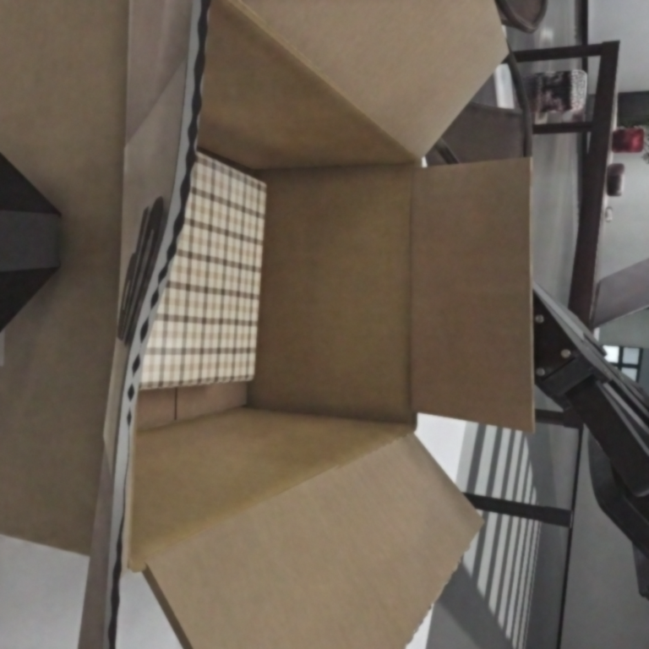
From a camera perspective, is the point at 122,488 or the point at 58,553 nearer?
the point at 122,488

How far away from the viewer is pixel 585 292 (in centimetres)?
160.3

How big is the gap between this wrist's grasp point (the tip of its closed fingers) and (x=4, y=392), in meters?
0.04

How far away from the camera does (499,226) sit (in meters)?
0.32

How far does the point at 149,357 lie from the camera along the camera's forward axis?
0.848 feet

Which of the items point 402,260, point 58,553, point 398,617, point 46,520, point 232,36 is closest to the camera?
point 46,520

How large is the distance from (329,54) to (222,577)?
16.6 centimetres

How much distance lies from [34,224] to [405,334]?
233 millimetres

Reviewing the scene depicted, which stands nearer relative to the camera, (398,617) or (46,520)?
(46,520)

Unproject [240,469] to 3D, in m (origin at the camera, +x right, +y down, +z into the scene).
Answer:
(-0.030, 0.052, 0.237)

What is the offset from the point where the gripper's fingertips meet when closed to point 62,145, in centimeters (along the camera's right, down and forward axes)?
(1.4, -2.2, 0.1)

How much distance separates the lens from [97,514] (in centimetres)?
10.7

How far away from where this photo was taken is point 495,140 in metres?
1.83

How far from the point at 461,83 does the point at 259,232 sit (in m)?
0.12

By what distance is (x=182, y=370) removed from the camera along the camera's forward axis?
280 mm

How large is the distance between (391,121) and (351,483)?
15.4 cm

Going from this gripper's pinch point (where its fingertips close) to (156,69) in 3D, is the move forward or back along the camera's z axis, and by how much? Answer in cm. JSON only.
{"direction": "back", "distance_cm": 4.5}

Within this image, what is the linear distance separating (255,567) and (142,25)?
0.446 feet

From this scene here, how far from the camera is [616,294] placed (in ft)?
5.31

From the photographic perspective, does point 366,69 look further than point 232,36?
Yes

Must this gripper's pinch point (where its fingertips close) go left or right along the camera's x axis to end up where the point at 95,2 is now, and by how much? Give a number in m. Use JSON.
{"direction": "right", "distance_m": 0.023}

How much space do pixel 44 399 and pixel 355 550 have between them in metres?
0.12

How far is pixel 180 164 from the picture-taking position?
8.3 centimetres

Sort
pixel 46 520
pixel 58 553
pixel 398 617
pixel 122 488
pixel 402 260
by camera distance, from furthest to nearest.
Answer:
pixel 402 260, pixel 58 553, pixel 398 617, pixel 46 520, pixel 122 488

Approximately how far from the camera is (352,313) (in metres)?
0.36

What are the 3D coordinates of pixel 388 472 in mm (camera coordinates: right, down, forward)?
(28, 65, 289)

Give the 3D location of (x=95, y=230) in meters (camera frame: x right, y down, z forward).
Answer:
(-0.052, -0.022, 0.152)
